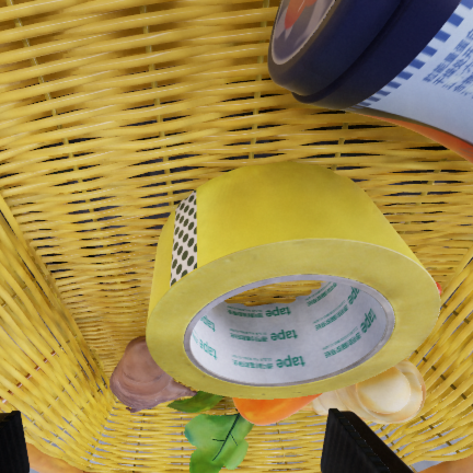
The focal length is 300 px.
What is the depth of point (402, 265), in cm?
9.1
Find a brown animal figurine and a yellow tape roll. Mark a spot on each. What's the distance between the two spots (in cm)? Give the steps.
Brown animal figurine: pixel (142, 388), depth ~ 18.7 cm
Yellow tape roll: pixel (366, 274), depth ~ 9.3 cm
Offset in the image plane ~ 11.8 cm
Depth offset = 18.7 - 9.3 = 9.4 cm
Distance = sqrt(offset in the image plane**2 + depth offset**2) = sqrt(11.8**2 + 9.4**2) = 15.1 cm
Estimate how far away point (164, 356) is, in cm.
12.5
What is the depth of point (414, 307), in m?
0.104
